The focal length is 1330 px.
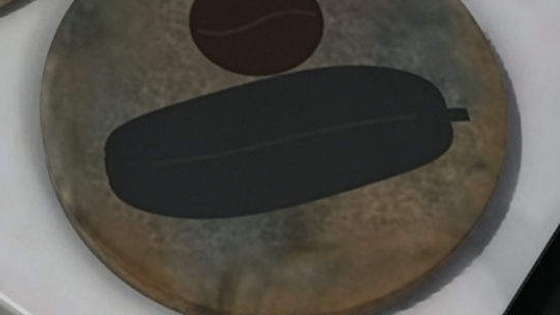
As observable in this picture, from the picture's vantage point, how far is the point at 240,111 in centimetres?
27.7

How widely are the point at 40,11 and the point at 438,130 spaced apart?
9.1 cm

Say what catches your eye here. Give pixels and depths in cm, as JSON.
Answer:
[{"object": "coaster", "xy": [260, 69], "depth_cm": 28.2}]

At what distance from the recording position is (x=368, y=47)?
287 millimetres

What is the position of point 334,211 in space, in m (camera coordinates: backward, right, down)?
(-0.269, 0.011, 0.011)

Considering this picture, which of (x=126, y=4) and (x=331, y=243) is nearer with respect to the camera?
(x=331, y=243)

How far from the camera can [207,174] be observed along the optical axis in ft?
0.885

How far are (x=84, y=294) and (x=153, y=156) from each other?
3.1cm

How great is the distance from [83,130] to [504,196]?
90 millimetres

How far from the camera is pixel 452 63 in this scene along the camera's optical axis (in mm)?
287

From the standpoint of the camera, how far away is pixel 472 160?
0.909ft

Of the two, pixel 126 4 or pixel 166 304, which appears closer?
pixel 166 304

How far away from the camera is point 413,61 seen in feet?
0.941

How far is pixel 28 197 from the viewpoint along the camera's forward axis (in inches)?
10.82

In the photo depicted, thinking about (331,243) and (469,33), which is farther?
(469,33)

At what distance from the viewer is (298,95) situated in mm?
280

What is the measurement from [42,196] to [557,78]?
0.386 ft

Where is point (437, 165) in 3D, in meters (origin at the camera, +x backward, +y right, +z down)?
(-0.276, 0.033, 0.002)
